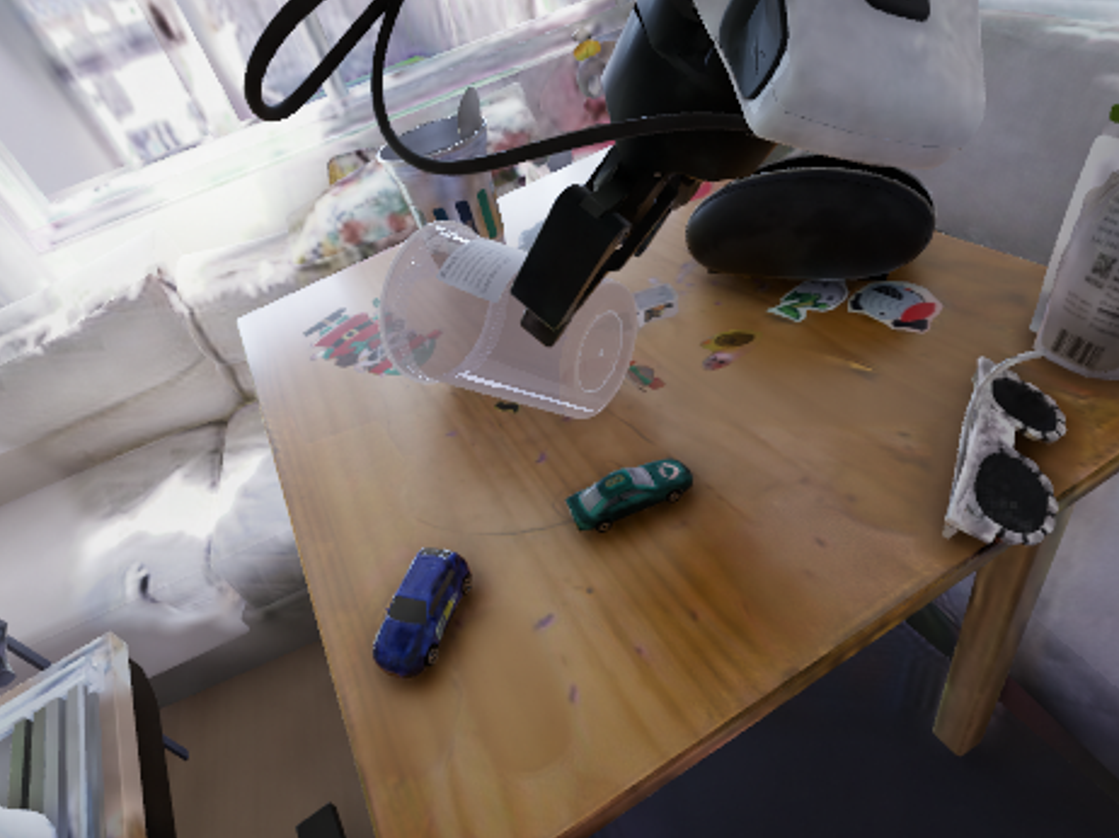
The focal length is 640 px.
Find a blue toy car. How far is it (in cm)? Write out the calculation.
Position in the image: (420, 638)
Opposite edges: (391, 675), (451, 550)
Apparent size = √((451 - 391)² + (675 - 550)²) = 139 px
True size ≈ 6.7 cm
Distance = focal length × true size / apparent size = 640 × 6.7 / 139 = 30.8 cm
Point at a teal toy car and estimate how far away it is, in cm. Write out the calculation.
Position in the image: (650, 480)
Opposite edges: (571, 517), (687, 468)
Apparent size = √((687 - 571)² + (517 - 468)²) = 126 px
True size ≈ 7.0 cm
Distance = focal length × true size / apparent size = 640 × 7.0 / 126 = 35.6 cm
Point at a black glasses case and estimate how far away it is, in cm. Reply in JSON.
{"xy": [865, 243], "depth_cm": 40.9}
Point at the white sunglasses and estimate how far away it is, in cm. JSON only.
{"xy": [1023, 514], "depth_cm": 28.4}
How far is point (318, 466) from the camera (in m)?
0.455
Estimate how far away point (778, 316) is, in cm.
44.5
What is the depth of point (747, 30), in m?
0.171
